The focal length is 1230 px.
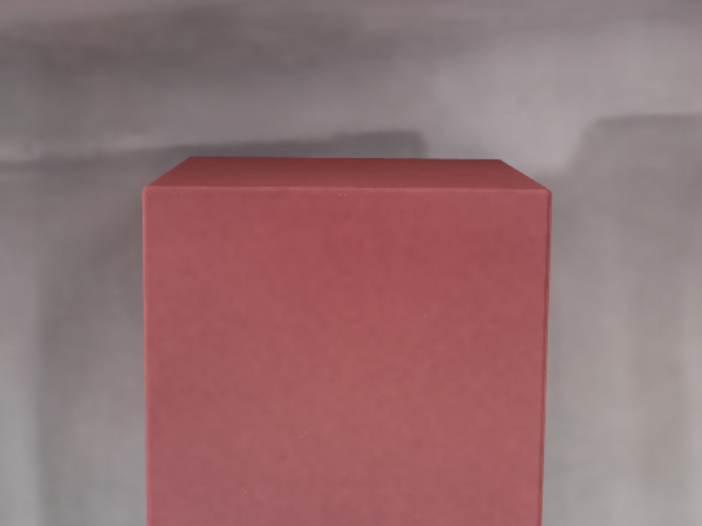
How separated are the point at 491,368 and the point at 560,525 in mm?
91

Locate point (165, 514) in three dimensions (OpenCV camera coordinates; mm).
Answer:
(-33, 45, 222)

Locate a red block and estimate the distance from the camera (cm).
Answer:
[319,301], 21.6 cm

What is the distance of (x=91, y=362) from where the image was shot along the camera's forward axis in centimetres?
28.6

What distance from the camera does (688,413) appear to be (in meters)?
0.290

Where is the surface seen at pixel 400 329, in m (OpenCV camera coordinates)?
(0.009, 0.012, 0.217)

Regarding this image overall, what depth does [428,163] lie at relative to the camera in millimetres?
263

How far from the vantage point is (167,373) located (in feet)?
0.715

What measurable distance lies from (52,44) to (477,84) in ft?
0.313

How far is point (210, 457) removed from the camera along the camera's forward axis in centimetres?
22.1

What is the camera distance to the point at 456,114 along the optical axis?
278 millimetres

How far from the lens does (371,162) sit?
0.870 feet

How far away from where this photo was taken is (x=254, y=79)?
0.276 metres
